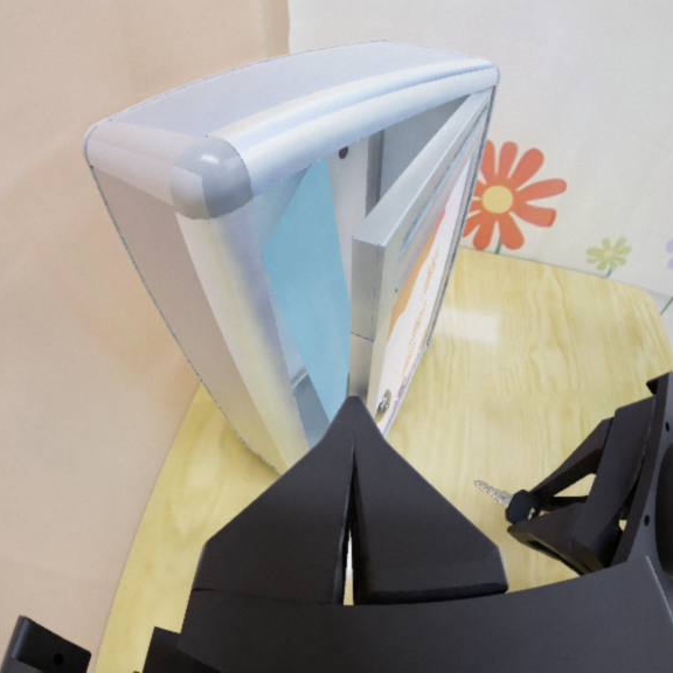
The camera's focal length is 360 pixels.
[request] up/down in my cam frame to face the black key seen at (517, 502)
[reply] down
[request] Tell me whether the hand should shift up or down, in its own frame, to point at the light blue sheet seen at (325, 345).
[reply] down
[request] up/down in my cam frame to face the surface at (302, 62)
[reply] up
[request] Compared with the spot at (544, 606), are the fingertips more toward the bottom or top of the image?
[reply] top
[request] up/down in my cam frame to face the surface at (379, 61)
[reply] up
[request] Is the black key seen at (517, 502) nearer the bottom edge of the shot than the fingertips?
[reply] yes
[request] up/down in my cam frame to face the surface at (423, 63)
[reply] up
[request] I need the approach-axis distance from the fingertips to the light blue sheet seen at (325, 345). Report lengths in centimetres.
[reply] 11.6 centimetres
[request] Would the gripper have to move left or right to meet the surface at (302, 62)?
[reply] left
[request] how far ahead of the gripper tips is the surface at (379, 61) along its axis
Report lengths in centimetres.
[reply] 7.3 centimetres
